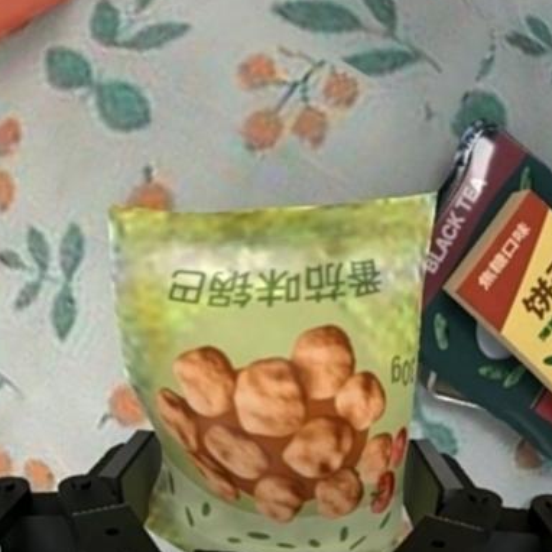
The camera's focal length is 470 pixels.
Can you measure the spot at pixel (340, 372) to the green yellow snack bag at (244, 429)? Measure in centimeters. 2.8
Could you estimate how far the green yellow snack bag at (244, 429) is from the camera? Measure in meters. 0.111
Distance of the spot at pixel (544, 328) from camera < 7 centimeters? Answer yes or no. No
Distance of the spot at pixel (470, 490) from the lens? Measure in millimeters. 95
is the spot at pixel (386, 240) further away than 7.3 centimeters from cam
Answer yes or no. Yes
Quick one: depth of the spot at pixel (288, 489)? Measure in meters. 0.113
